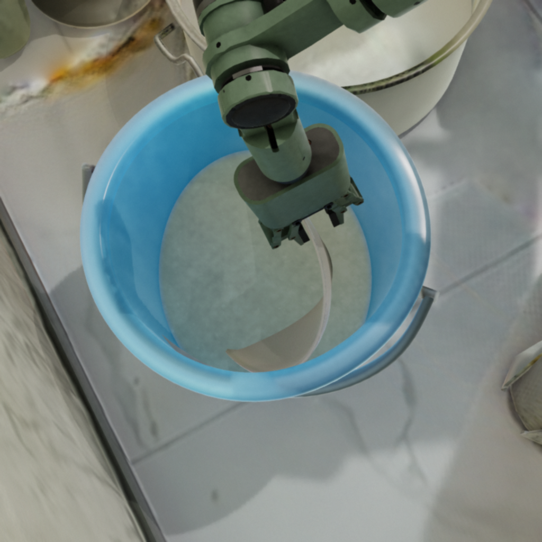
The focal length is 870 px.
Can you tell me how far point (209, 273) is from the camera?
3.429 feet

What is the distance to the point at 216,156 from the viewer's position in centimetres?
98.4

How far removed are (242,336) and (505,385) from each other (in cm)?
33.1

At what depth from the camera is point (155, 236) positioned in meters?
1.010

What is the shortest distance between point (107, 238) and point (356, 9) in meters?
0.378

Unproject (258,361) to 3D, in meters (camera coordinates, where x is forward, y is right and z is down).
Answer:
(1.055, -0.015, 0.110)

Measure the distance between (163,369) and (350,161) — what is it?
0.307m

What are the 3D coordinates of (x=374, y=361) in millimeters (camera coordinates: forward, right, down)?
(890, 106, 93)

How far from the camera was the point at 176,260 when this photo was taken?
1.042 metres

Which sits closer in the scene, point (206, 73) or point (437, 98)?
point (206, 73)

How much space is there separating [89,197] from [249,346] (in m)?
0.322

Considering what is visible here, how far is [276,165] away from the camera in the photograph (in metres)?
0.686

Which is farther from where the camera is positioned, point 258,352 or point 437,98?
point 437,98

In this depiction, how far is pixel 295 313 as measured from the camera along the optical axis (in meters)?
1.059

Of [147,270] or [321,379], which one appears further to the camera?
[147,270]

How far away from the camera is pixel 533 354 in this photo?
3.308 feet

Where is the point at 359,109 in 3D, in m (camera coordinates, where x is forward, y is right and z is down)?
(0.851, 0.087, -0.158)

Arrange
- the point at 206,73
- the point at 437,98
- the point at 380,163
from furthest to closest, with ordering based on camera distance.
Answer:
the point at 437,98, the point at 380,163, the point at 206,73

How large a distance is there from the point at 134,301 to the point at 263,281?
213 millimetres

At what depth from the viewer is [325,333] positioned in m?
1.067

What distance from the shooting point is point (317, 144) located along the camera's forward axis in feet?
2.463

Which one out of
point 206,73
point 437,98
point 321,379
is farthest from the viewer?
point 437,98

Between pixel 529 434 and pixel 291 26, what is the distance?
2.161 feet
